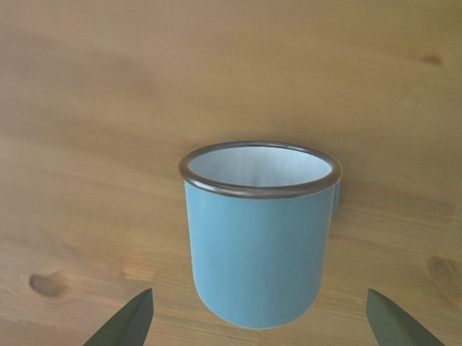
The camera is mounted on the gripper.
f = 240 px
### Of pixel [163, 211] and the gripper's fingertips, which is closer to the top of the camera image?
pixel [163, 211]

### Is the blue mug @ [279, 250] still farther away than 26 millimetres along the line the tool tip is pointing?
no

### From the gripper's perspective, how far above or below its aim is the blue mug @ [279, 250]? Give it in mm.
up: 13 millimetres

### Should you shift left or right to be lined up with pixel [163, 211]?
left

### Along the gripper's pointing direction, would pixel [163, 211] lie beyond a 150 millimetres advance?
no

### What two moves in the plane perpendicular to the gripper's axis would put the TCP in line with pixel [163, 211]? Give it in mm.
left: 73 millimetres; down: 10 millimetres

